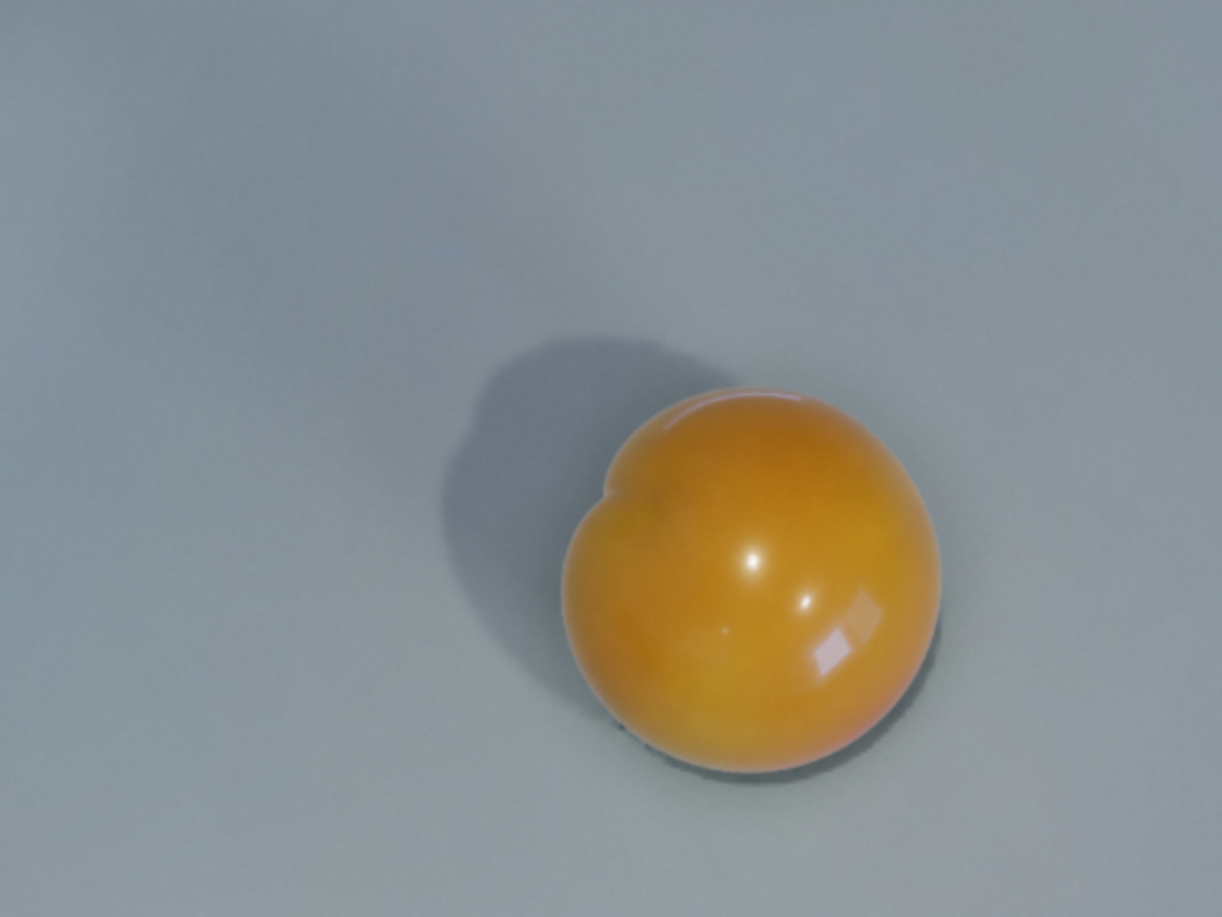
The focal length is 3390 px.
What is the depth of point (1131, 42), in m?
0.601
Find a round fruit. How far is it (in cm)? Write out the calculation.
Pixel: (799, 619)
Edge pixels: (665, 752), (847, 412)
Apparent span = √((847 - 665)² + (752 - 412)²) = 386 px
Actual span ≈ 6.1 cm
Depth = focal length · actual span / apparent span = 3390 · 6.1 / 386 = 53.6 cm
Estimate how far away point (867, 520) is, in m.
0.520
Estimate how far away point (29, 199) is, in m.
0.588
